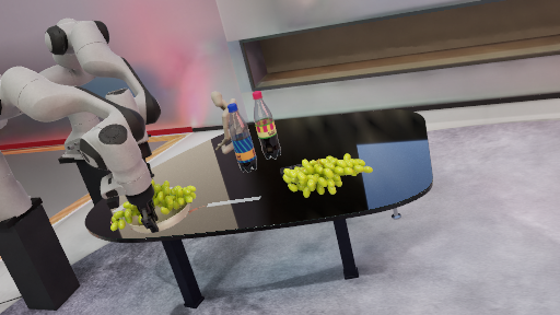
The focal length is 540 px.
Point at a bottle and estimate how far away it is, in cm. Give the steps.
Pixel: (263, 109)
Edges: (258, 97), (273, 158)
Size in the image = sqrt((273 - 258)^2 + (158 - 97)^2) = 63 px
Physical size ≈ 21.4 cm
Depth = focal length * physical size / size in the image = 540 * 21.4 / 63 = 183.4 cm
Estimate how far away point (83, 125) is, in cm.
222.3
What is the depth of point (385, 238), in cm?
191.4
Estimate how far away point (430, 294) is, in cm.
160.6
